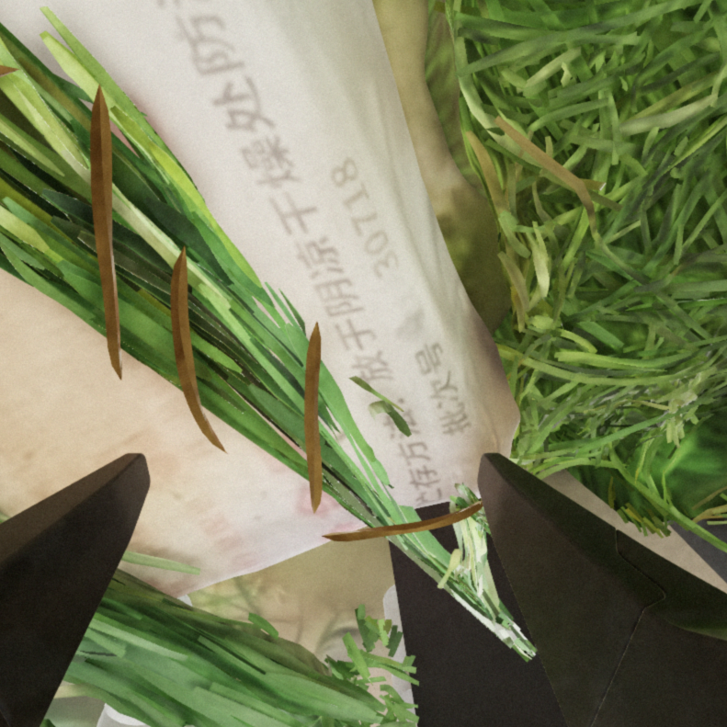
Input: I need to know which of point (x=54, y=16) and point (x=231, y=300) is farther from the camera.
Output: Point (x=231, y=300).
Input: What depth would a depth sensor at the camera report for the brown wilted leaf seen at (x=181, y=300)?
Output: Estimated at 4.6 inches.
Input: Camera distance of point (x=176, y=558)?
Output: I'd say 7.6 inches.
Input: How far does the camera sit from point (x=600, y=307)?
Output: Estimated at 10.6 inches.
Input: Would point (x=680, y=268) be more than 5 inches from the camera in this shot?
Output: Yes.
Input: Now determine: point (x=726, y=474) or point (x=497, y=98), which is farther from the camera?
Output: Point (x=726, y=474), by depth.
